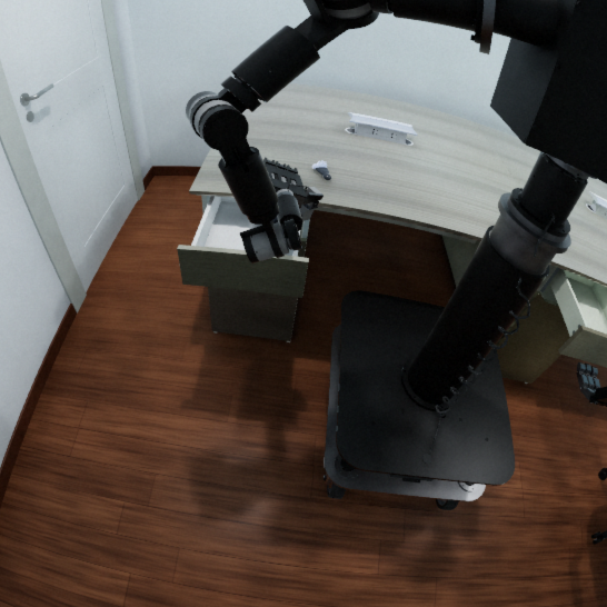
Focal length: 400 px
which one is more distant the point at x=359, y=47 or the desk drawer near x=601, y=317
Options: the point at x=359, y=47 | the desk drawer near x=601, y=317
the point at x=359, y=47

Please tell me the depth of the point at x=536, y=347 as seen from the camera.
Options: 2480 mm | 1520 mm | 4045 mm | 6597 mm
1520 mm

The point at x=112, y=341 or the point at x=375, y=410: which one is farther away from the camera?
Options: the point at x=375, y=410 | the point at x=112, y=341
the point at x=112, y=341

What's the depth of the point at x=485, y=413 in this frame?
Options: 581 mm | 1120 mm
1120 mm

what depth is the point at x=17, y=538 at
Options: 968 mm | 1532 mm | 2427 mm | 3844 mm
968 mm

